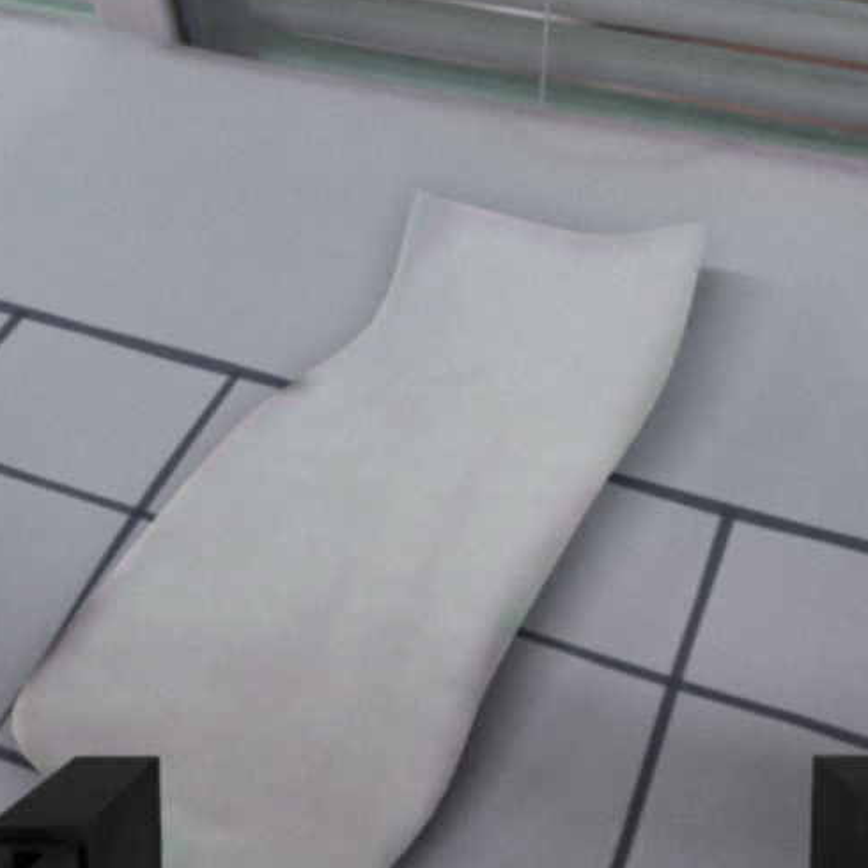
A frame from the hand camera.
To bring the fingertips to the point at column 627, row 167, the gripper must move 5.0 centimeters right, 13.0 centimeters up and 26.7 centimeters forward.
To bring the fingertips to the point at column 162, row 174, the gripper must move 10.2 centimeters left, 12.7 centimeters up and 26.3 centimeters forward.
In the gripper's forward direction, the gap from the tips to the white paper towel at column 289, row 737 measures 13.3 centimeters.
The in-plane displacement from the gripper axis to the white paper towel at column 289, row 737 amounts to 4.1 centimeters left and 2.4 centimeters down.
